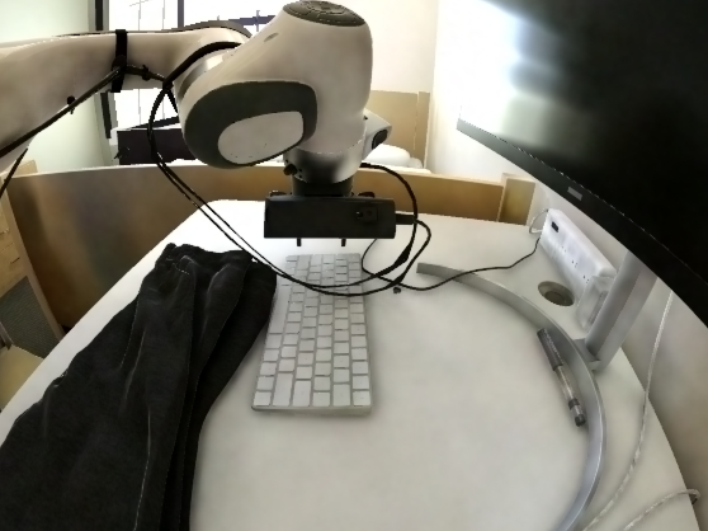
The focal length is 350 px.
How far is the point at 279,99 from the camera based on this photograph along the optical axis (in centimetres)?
23.6

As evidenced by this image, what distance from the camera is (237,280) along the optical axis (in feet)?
1.257

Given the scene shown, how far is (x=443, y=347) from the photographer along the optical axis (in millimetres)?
382

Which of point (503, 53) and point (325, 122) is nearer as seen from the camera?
point (325, 122)

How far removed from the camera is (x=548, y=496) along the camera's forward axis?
0.222 m

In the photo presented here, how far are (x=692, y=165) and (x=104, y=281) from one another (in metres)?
1.445

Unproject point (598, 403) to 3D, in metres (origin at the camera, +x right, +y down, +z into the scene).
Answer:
(0.252, 0.139, 0.280)

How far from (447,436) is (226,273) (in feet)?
0.958

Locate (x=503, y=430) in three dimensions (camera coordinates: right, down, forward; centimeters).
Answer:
(14.2, 15.3, 28.6)

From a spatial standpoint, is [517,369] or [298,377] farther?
[517,369]

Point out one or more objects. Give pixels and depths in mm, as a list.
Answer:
- white power strip (583, 277): 454 mm
- pen (543, 334): 381 mm
- white keyboard (306, 370): 333 mm

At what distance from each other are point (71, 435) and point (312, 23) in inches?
14.78

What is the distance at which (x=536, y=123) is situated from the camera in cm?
29.7

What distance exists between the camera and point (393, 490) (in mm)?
237

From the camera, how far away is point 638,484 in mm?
211

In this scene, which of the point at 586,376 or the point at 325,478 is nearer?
the point at 325,478

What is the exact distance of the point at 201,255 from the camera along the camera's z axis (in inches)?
16.74

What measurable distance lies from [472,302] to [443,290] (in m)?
0.046
